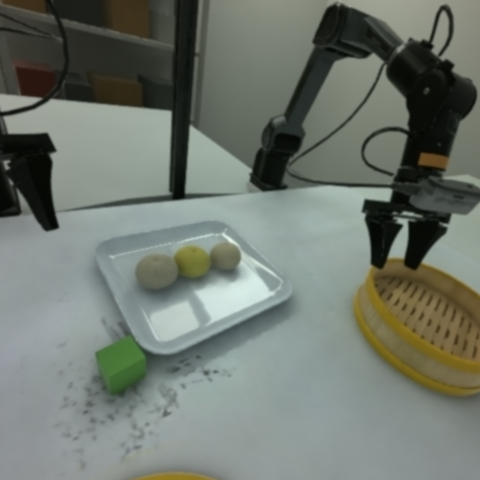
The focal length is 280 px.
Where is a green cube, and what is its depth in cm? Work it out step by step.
Pixel: (121, 356)
Edges: (110, 344), (132, 383)
Apparent span = √((132 − 110)² + (383 − 344)²) = 45 px
True span ≈ 4.5 cm
Distance = focal length × true span ÷ apparent span = 280 × 4.5 ÷ 45 = 28.0 cm
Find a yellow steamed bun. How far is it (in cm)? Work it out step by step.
Pixel: (186, 261)
Edges: (177, 267), (208, 254)
Apparent span = √((208 − 177)² + (267 − 254)²) = 34 px
True span ≈ 4.8 cm
Distance = focal length × true span ÷ apparent span = 280 × 4.8 ÷ 34 = 39.5 cm
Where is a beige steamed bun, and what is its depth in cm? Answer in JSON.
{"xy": [219, 257], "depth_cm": 42.8}
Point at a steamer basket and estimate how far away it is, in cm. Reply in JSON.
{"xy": [462, 336], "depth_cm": 42.4}
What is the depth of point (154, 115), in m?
1.227
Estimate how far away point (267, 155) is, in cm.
74.4
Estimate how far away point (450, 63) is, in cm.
34.9
